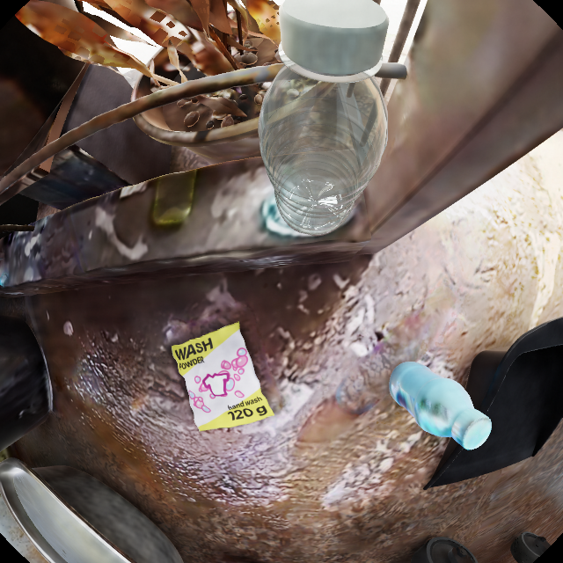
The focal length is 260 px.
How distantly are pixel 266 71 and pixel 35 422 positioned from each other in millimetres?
644

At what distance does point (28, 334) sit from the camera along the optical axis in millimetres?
337

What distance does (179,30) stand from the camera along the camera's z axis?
3.92 inches

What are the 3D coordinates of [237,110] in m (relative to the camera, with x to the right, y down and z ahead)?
(-0.037, -0.144, 0.184)

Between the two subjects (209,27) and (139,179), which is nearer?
(209,27)

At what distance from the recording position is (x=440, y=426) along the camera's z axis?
0.174 metres

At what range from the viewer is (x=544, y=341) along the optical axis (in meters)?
0.193

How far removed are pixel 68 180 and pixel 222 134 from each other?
190mm

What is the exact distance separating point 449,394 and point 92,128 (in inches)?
12.90

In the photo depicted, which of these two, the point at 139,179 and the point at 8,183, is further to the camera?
the point at 139,179

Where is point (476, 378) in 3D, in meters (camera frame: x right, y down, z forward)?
(0.262, 0.131, 0.264)

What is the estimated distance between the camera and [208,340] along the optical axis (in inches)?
12.26

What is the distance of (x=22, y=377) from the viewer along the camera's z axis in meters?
0.276

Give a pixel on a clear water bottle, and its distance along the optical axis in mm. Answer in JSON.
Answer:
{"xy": [302, 151], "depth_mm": 85}

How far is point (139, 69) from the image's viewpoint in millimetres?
115

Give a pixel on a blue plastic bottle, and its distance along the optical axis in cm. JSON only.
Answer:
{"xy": [413, 383], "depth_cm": 24.1}

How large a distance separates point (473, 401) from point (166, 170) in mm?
543

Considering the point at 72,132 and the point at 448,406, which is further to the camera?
the point at 448,406

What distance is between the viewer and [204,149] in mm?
217

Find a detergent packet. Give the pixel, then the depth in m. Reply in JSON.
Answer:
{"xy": [233, 401], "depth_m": 0.299}
